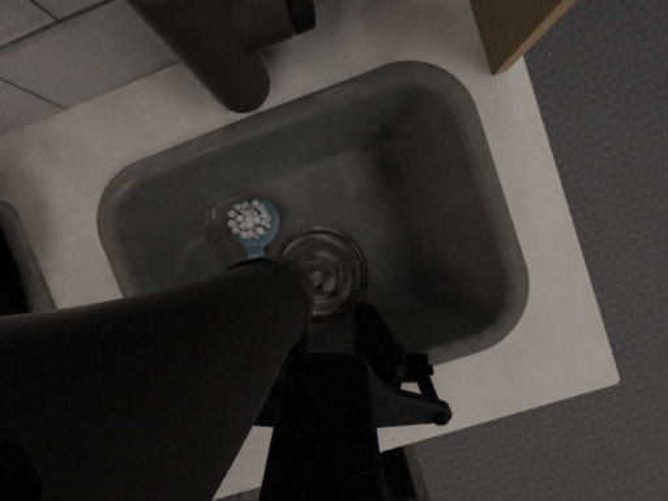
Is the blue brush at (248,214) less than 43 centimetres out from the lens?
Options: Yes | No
Yes
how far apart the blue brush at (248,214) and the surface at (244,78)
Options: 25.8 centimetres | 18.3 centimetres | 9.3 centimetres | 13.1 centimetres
9.3 centimetres
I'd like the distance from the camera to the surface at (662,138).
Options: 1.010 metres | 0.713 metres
0.713 metres
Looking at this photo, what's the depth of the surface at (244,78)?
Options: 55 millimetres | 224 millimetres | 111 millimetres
111 millimetres
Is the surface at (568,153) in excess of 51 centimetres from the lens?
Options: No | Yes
Yes
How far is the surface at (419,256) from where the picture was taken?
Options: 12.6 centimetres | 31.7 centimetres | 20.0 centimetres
20.0 centimetres
